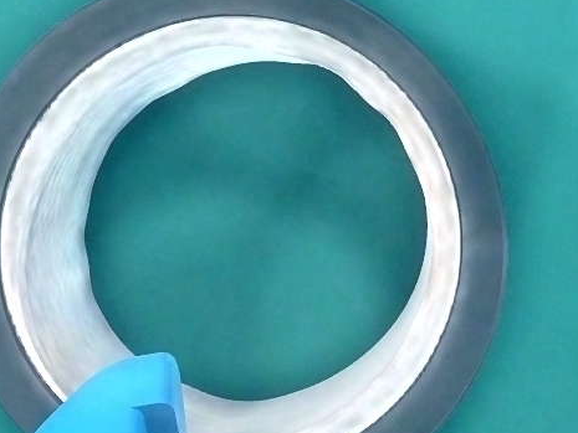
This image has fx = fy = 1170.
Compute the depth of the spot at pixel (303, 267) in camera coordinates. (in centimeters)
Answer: 12.9 cm
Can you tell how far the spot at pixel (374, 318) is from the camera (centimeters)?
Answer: 12.9 cm
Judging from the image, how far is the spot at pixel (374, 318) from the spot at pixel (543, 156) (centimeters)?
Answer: 2.6 cm
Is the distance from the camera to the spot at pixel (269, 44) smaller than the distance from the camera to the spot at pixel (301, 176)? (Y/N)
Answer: Y
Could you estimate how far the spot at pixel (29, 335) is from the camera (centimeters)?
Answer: 11.3 cm
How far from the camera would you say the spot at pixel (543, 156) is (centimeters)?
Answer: 12.5 cm
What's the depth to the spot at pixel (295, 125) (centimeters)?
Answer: 12.8 cm
